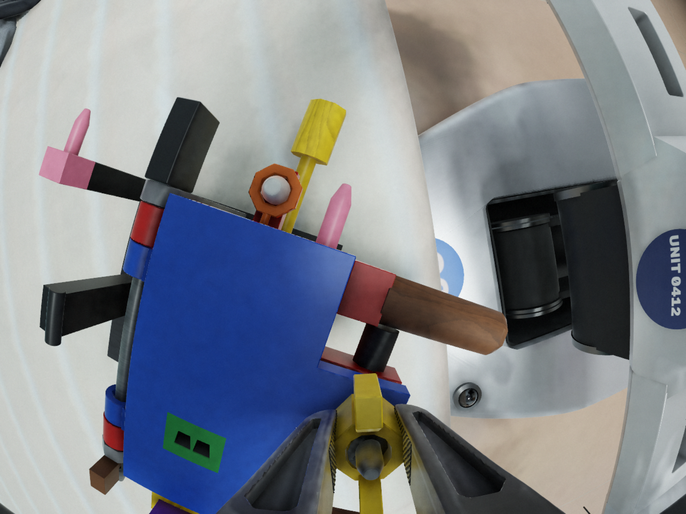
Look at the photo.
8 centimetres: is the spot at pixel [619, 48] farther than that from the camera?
yes

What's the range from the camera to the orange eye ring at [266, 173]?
~11.0 centimetres

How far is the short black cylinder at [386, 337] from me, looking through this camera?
~11.5 centimetres

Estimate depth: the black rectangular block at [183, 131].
~10.0 centimetres

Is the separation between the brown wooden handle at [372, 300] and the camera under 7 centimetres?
no

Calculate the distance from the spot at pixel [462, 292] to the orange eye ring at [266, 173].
~34.5 centimetres

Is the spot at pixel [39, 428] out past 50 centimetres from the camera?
no

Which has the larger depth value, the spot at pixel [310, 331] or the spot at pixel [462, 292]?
the spot at pixel [462, 292]

